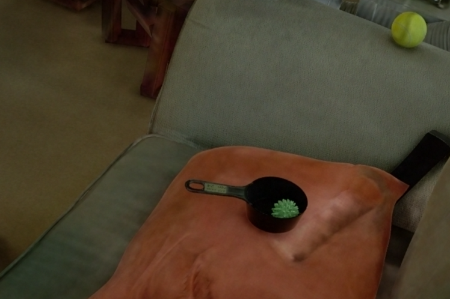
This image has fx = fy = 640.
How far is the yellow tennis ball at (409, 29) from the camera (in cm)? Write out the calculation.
Real size: about 6.3 cm
Edge pixels: (409, 12), (409, 47)
Size in the image = 47 - 12 = 35 px
Depth = focal length * real size / size in the image = 640 * 6.3 / 35 = 115.2 cm
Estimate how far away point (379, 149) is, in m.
1.158
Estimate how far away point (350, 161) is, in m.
1.181
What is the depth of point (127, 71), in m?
2.163
